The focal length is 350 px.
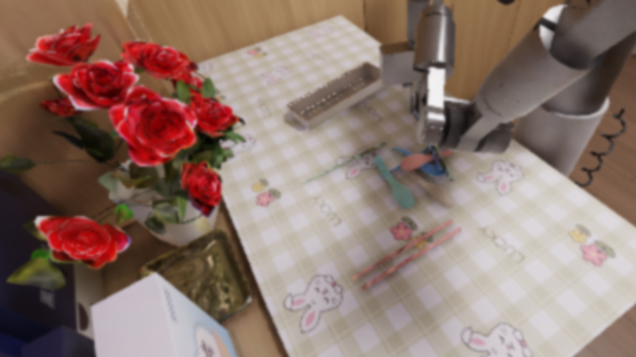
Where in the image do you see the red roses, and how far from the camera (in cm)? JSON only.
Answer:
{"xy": [159, 143], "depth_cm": 47.2}

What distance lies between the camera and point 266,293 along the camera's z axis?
631mm

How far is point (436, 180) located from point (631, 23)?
0.495m

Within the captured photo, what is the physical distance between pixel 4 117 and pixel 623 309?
1003 millimetres

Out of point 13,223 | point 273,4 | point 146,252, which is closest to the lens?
point 13,223

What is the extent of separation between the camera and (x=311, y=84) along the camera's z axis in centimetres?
103.7

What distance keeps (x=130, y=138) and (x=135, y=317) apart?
0.661 ft

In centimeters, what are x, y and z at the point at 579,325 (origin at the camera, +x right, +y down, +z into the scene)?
(40.6, 22.8, 49.3)

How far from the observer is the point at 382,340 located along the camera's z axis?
21.35 inches

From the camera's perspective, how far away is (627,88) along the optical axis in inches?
73.25

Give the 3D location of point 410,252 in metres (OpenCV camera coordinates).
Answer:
(0.177, 0.136, 0.628)

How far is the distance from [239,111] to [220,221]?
355 millimetres

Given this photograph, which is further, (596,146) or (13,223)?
(596,146)

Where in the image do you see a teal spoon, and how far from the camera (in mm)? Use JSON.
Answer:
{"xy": [404, 196], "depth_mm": 690}

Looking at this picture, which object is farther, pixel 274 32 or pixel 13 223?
pixel 274 32

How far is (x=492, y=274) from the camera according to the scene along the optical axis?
571 mm

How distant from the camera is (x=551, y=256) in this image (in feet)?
1.865

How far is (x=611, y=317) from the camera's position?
0.490 metres

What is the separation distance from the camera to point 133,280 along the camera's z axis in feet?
2.388

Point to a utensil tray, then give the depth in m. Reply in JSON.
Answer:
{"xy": [370, 72], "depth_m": 1.001}
